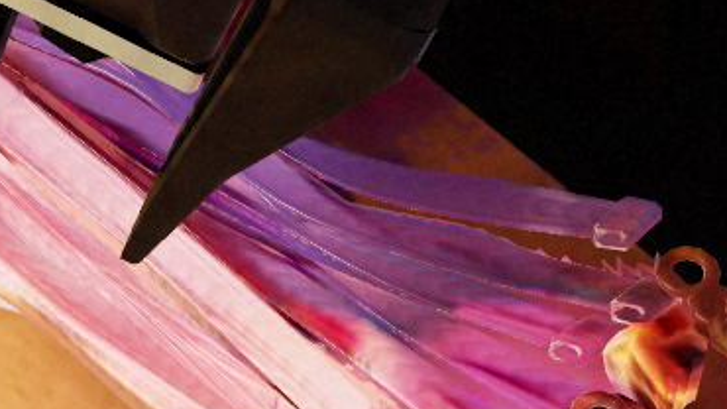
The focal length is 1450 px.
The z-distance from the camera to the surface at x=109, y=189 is 46.9 cm.
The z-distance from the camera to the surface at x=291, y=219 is 47.1 cm.
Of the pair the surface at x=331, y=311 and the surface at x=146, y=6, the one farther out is the surface at x=331, y=311.
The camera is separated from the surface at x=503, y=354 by 44.3 cm.
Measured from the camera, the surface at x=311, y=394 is 43.0 cm away.
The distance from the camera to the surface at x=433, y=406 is 42.6 cm.
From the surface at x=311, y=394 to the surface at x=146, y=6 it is 31.5 cm.
